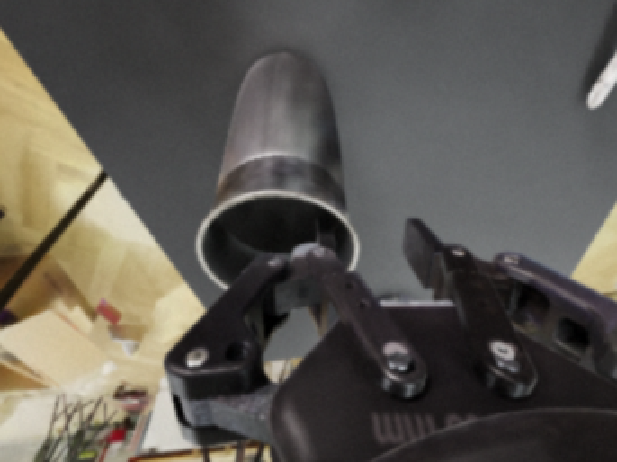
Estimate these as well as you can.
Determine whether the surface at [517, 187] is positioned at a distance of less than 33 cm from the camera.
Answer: no
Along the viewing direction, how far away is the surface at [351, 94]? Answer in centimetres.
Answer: Around 32.5 cm.
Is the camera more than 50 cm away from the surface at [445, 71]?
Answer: no
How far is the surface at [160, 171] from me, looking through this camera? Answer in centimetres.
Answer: 38.1 cm, roughly.
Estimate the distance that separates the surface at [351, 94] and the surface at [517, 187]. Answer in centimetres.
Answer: Close to 27.6 cm.
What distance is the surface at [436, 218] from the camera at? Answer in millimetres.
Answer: 453 mm from the camera.
